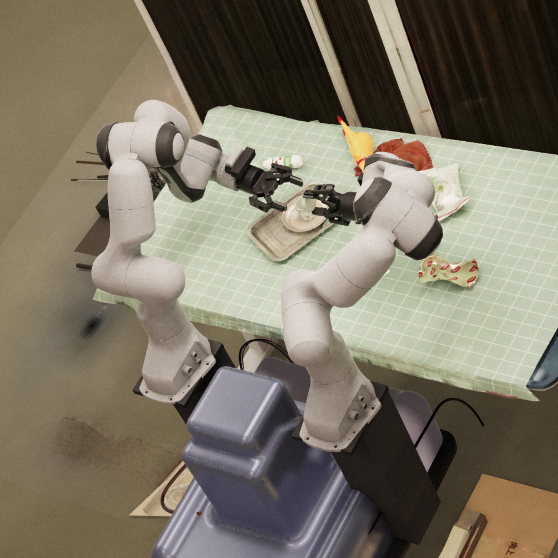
[request] Tell me how far into the scene point (352, 371) sits, measured from the camera. Reply in plain English.
[reply] The camera is separated from point (352, 371) by 12.8 ft.
[request] In the actual world, the rubber chicken at pixel (363, 148) is how far from the gold packet at pixel (467, 277)? Reply in plain English.
[reply] The rubber chicken at pixel (363, 148) and the gold packet at pixel (467, 277) sit about 1.8 ft from each other.
[request] What's the range from the camera to the gold packet at pixel (467, 277)? Reply in plain English.
[reply] Along the camera's viewing axis, the gold packet at pixel (467, 277) is 13.5 ft out.
[request] What's the depth of the rubber chicken at pixel (363, 148) in this frame? Reply in plain English.
[reply] The rubber chicken at pixel (363, 148) appears at a camera distance of 14.7 ft.
